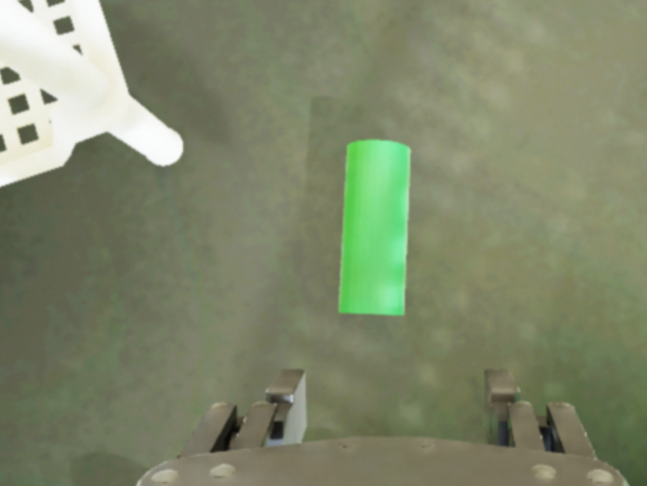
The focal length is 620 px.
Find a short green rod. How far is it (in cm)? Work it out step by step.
Location: (382, 289)
Edge pixels: (371, 313), (378, 140)
Span in the image = sqrt((378 - 371)^2 + (313 - 140)^2) = 173 px
Physical span: about 7.8 cm
Depth = focal length * physical span / span in the image = 620 * 7.8 / 173 = 28.0 cm
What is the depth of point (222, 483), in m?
0.11
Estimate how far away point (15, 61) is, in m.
0.18
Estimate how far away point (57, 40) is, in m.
0.20
